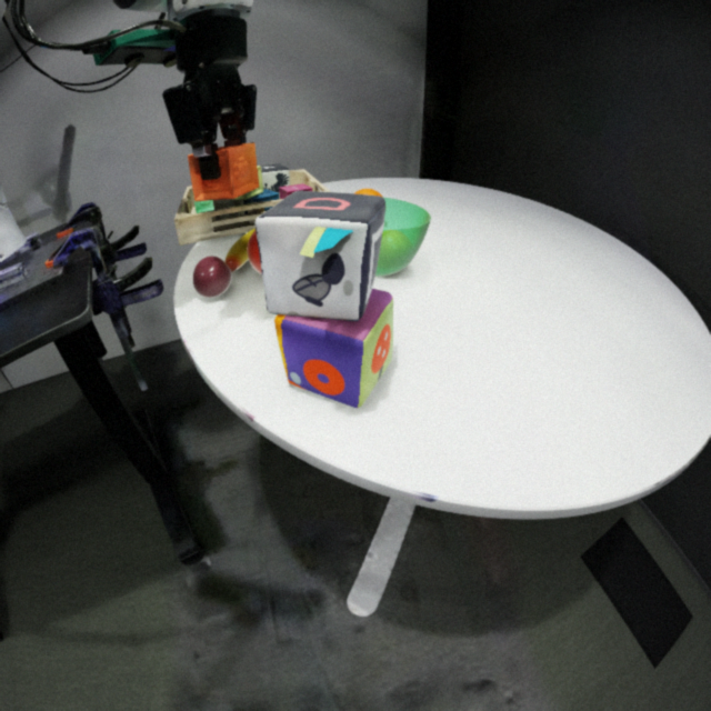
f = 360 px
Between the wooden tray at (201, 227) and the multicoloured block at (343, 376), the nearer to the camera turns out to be the multicoloured block.
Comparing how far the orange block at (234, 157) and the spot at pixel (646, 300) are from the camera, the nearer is the orange block at (234, 157).
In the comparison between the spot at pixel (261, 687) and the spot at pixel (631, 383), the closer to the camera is the spot at pixel (631, 383).
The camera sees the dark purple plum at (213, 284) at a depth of 0.420m.
